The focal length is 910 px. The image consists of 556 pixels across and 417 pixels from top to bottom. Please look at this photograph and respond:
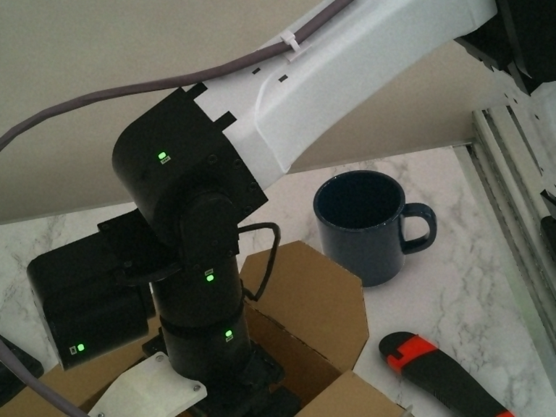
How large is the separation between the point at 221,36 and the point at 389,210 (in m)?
0.28

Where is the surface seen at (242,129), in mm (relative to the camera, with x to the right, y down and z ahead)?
(-20, -44, 504)

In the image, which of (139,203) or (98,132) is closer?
(139,203)

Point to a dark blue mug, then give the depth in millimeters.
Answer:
[356,218], 959 millimeters

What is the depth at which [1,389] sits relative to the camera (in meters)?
0.87

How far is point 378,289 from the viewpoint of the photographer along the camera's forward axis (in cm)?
91.6

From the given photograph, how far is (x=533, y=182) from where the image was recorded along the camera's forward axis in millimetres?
1000

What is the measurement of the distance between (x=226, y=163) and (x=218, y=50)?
1.774ft

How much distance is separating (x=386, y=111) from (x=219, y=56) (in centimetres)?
22.1

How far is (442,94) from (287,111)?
61.9cm

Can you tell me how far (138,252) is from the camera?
0.54 meters

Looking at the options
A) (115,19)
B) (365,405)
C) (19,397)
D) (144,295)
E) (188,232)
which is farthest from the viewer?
(115,19)

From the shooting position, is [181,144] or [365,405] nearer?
[181,144]

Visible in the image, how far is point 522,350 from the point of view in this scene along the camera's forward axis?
0.84m

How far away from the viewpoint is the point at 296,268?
68.5cm

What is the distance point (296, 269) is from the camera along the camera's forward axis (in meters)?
0.69

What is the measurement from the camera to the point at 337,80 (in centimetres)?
52.5

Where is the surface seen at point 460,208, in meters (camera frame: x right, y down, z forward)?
(0.198, 0.000, 0.987)
